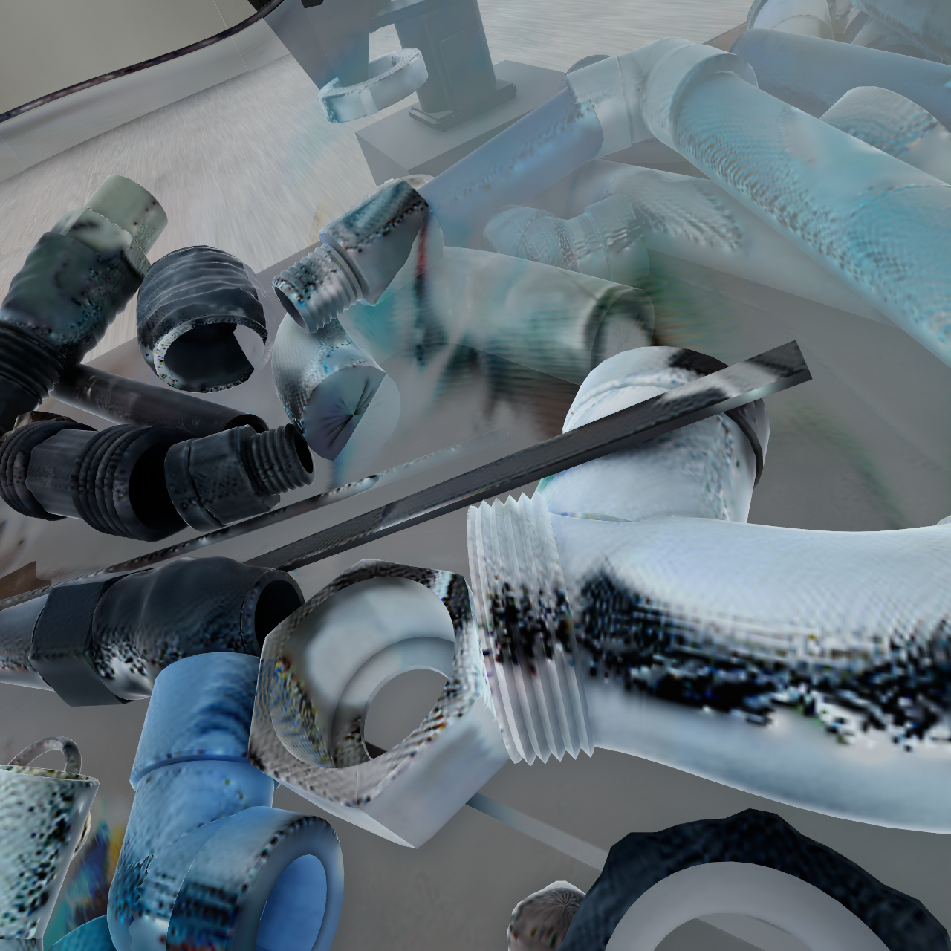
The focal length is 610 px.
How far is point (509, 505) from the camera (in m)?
0.11
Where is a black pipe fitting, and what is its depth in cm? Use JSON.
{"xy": [183, 306], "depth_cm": 23.5}
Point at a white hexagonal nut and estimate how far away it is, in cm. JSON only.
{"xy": [449, 755], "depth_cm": 10.6}
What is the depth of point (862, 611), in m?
0.08
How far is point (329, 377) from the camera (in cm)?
17.9
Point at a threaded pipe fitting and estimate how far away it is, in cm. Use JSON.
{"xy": [358, 242], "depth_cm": 18.2}
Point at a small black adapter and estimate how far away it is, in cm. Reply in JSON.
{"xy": [250, 471], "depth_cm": 18.1}
